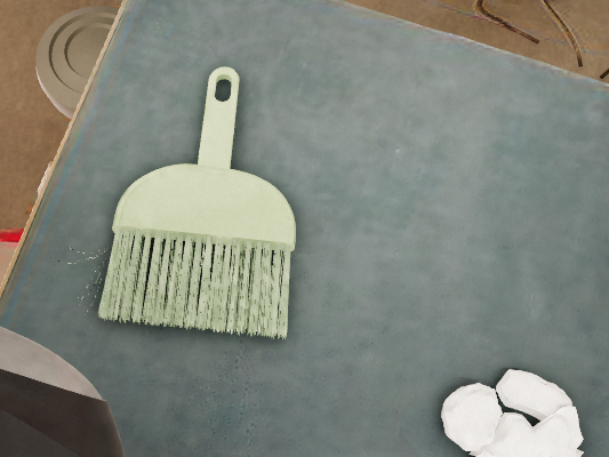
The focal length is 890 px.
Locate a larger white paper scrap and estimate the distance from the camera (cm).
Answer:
[530, 385], 58.9 cm

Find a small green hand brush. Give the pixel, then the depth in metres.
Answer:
(213,215), 0.604 metres

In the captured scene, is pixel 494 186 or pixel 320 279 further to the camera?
pixel 494 186

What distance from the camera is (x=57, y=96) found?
1352 mm

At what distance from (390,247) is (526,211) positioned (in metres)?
0.107

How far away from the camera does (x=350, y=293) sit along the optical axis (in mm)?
613

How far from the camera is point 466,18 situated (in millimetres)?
1562

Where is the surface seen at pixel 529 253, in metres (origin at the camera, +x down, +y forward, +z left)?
(0.018, 0.640, -0.162)

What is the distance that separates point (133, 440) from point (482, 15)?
119.6cm

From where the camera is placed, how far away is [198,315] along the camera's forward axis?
582 mm

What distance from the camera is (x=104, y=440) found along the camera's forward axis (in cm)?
23.2

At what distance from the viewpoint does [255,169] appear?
2.087 ft

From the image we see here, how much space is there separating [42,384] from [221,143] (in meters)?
0.418

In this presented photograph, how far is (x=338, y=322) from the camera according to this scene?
604mm

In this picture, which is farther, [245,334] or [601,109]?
[601,109]

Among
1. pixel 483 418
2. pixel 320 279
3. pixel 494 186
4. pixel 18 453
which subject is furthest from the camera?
pixel 494 186

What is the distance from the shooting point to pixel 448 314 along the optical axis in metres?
0.616

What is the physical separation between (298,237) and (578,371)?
0.215m

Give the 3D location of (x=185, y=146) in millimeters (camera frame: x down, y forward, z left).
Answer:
(-58, 636, 85)
